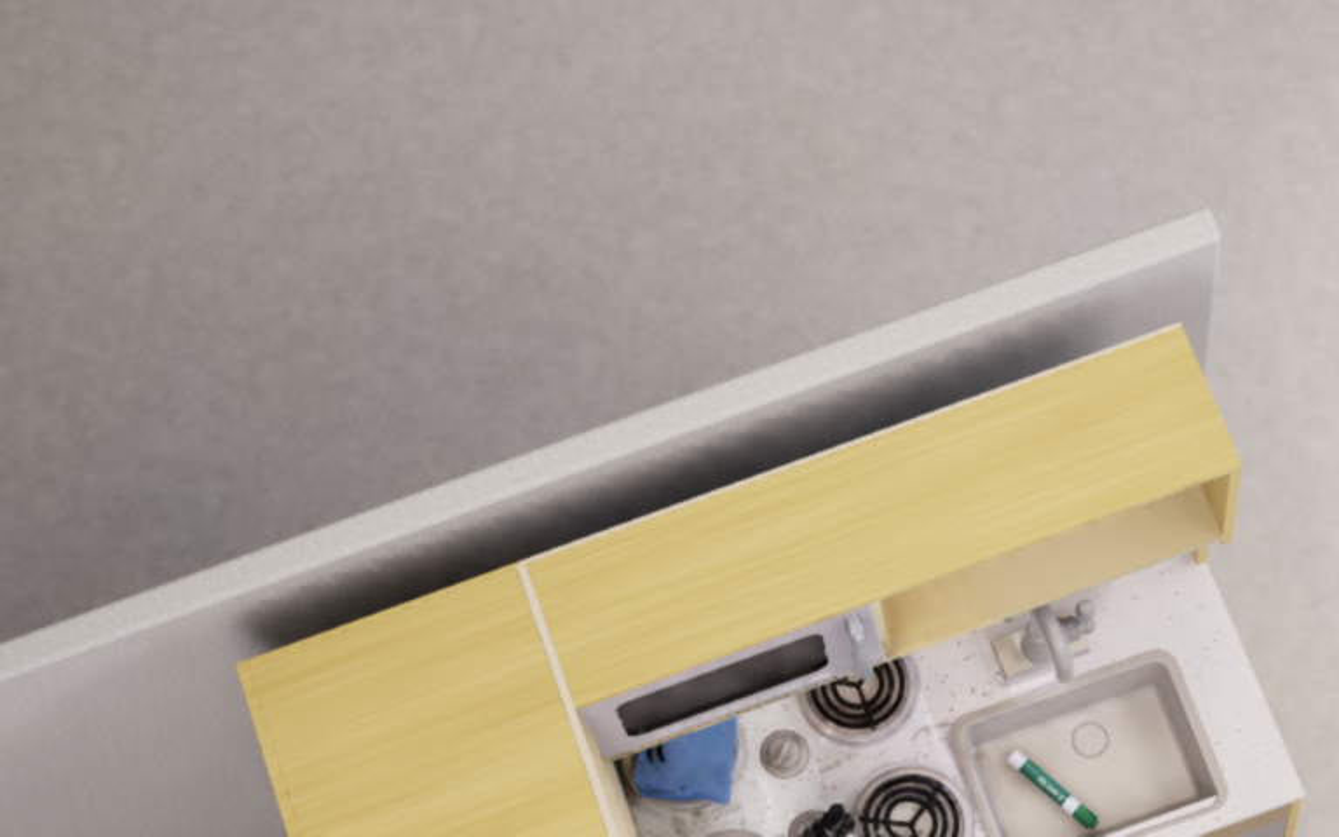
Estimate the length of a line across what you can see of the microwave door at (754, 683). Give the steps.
Actual size ≈ 30.4 cm
Edges: (594, 741), (879, 638)
Apparent size = √((879 − 594)² + (741 − 638)²) = 303 px
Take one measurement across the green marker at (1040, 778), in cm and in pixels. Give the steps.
Actual size ≈ 9.2 cm
Edges: (1011, 754), (1075, 808)
Apparent size = √((1075 − 1011)² + (808 − 754)²) = 84 px
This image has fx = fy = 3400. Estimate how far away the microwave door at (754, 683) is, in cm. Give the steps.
Distance from the camera = focal length × actual size / apparent size = 3400 × 30.4 / 303 = 341.1 cm
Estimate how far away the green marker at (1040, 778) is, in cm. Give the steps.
Distance from the camera = focal length × actual size / apparent size = 3400 × 9.2 / 84 = 372.4 cm
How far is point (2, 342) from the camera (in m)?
4.646
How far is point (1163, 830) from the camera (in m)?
3.621
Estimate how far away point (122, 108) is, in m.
4.750
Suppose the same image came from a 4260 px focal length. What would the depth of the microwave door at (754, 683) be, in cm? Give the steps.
Distance from the camera = focal length × actual size / apparent size = 4260 × 30.4 / 303 = 427.4 cm
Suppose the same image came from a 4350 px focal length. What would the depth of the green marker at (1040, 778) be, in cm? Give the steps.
Distance from the camera = focal length × actual size / apparent size = 4350 × 9.2 / 84 = 476.4 cm
